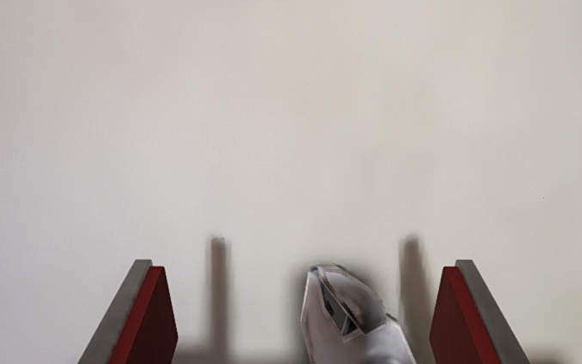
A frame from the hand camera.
<question>am i right that the point at (439, 355) is further from camera than the red handled pliers at (340, 355)
Answer yes or no.</question>
<answer>no</answer>
<question>the depth at the point at (374, 357), in inches? Tell me briefly.</question>
<answer>Approximately 6.6 in.</answer>
<question>The point at (310, 328) is how far from the camera, in inches? Tell me briefly.</question>
<answer>6.5 in from the camera.</answer>
<question>Determine the distance from the red handled pliers at (340, 355) to the point at (439, 355). (in inches) Tell me briefly.</question>
<answer>Looks like 2.8 in.</answer>
<question>For this photo, is the point at (370, 327) or the point at (434, 316) closer to the camera? Answer in a sentence.</question>
<answer>I'd say the point at (434, 316).</answer>
<question>I want to know how far the point at (154, 273) is from the camera. (in inches) Tell me briefly.</question>
<answer>About 3.8 in.</answer>
